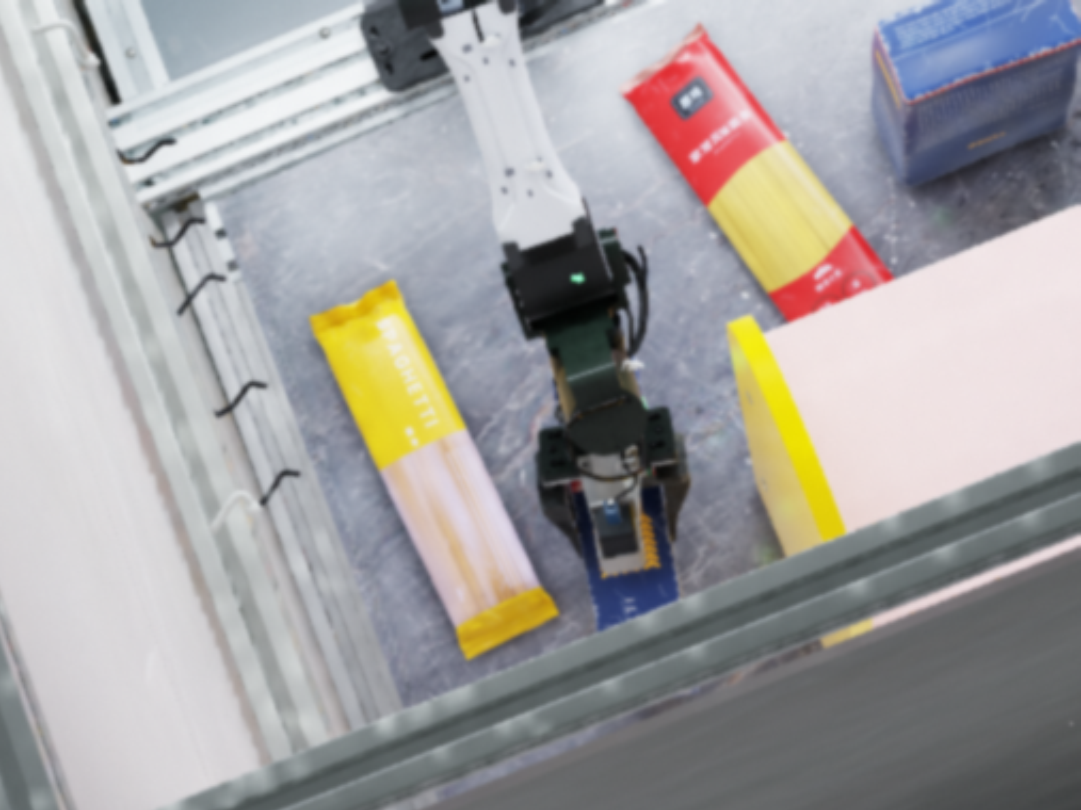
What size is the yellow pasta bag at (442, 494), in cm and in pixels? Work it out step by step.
Physical size ≈ 30.4 cm
Opposite edges: (348, 305), (513, 637)
Apparent size = √((513 − 348)² + (637 − 305)²) = 371 px
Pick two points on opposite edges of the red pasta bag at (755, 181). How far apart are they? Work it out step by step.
Physical size ≈ 8.3 cm
Opposite edges: (712, 215), (796, 151)
Apparent size = √((796 − 712)² + (215 − 151)²) = 106 px
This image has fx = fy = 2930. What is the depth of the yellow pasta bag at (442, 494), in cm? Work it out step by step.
Depth = focal length × physical size / apparent size = 2930 × 30.4 / 371 = 240.1 cm
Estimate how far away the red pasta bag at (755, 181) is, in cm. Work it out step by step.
Depth = focal length × physical size / apparent size = 2930 × 8.3 / 106 = 229.4 cm
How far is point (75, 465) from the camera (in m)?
1.646
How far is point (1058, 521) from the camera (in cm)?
111.7
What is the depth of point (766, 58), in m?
2.383
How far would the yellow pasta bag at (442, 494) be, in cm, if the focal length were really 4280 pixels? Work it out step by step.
Depth = focal length × physical size / apparent size = 4280 × 30.4 / 371 = 350.7 cm
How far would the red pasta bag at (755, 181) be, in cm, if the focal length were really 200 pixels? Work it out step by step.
Depth = focal length × physical size / apparent size = 200 × 8.3 / 106 = 15.7 cm
